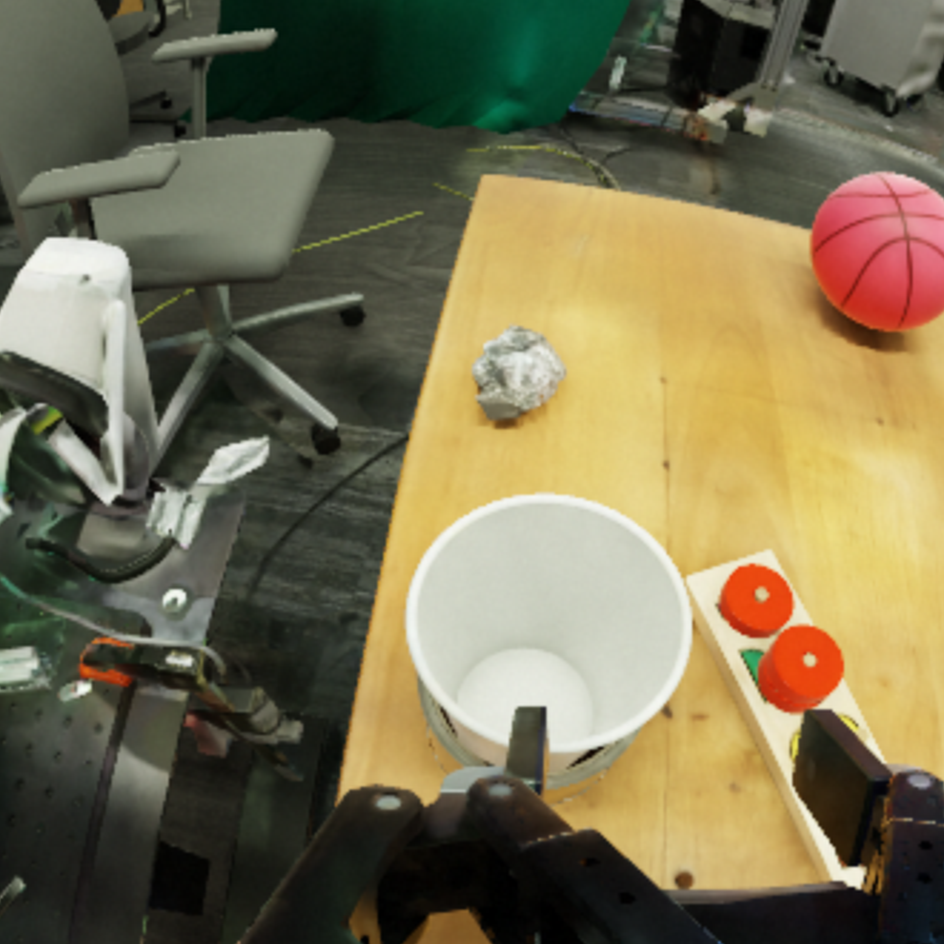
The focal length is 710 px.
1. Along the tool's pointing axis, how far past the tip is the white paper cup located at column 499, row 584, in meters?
0.110 meters
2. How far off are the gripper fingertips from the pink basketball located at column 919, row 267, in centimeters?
39.5 centimeters
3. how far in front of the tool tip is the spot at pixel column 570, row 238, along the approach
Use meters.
0.384 meters
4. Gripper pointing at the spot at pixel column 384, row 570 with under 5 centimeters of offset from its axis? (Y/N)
N
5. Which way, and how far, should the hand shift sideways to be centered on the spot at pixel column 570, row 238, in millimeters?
12 millimeters to the left
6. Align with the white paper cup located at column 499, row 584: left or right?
left
